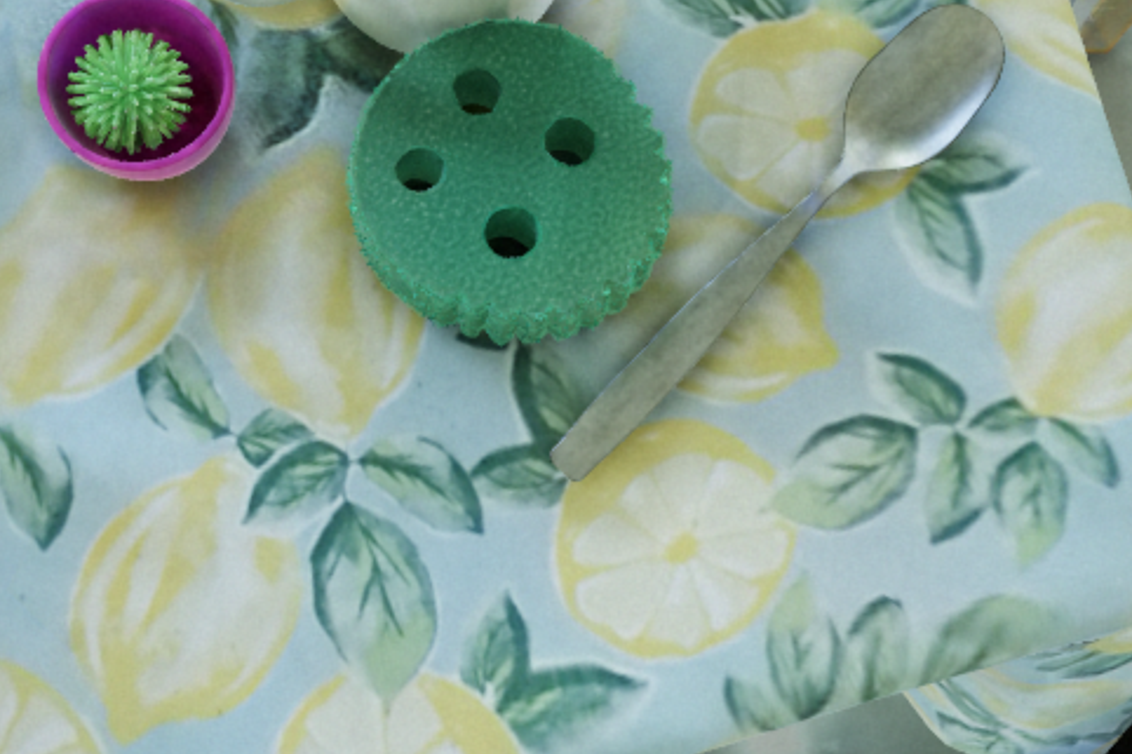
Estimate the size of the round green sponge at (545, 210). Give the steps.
True span ≈ 10.3 cm
Opposite edges: (380, 81), (641, 286)
Span in pixels = √((641 − 380)² + (286 − 81)²) = 332 px
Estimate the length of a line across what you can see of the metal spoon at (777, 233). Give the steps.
True span ≈ 20.6 cm
Opposite edges: (551, 460), (990, 21)
Span in pixels = √((990 − 551)² + (460 − 21)²) = 621 px
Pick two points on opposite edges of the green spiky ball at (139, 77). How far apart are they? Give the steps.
True span ≈ 3.8 cm
Opposite edges: (91, 138), (168, 42)
Span in pixels = √((168 − 91)² + (138 − 42)²) = 123 px
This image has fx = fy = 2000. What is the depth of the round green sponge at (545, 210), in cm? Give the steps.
Distance = focal length × true span / span in pixels = 2000 × 10.3 / 332 = 62.0 cm
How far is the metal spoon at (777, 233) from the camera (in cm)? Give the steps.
Distance = focal length × true span / span in pixels = 2000 × 20.6 / 621 = 66.3 cm
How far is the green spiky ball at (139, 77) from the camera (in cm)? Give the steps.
Distance = focal length × true span / span in pixels = 2000 × 3.8 / 123 = 61.8 cm
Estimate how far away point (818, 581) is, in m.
0.643
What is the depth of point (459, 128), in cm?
61.7
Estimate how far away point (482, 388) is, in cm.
64.1
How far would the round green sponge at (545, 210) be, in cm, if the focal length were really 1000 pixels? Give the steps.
Distance = focal length × true span / span in pixels = 1000 × 10.3 / 332 = 31.0 cm
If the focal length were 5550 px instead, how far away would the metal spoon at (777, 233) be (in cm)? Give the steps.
Distance = focal length × true span / span in pixels = 5550 × 20.6 / 621 = 184.1 cm
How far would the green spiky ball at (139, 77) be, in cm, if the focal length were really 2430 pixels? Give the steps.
Distance = focal length × true span / span in pixels = 2430 × 3.8 / 123 = 75.1 cm
